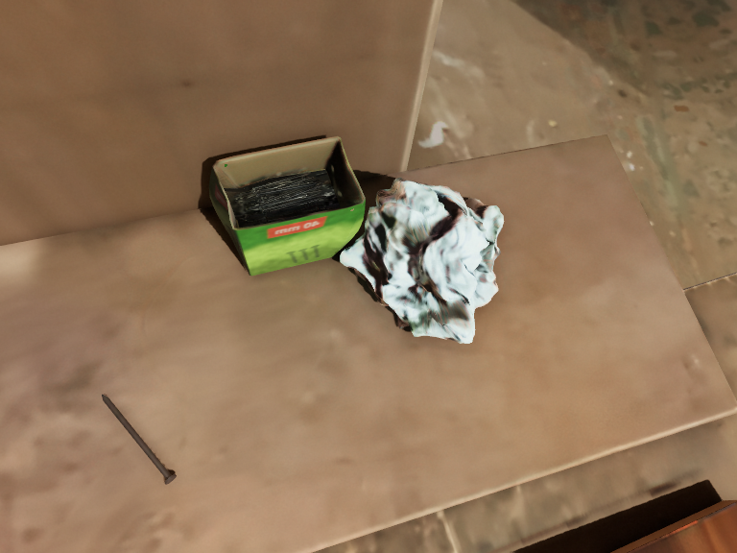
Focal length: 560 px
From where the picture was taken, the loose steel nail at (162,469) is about 334 millimeters away.
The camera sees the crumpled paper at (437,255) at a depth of 351 millimeters.
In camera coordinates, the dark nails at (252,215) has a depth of 348 millimeters.
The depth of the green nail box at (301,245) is 362 millimeters.
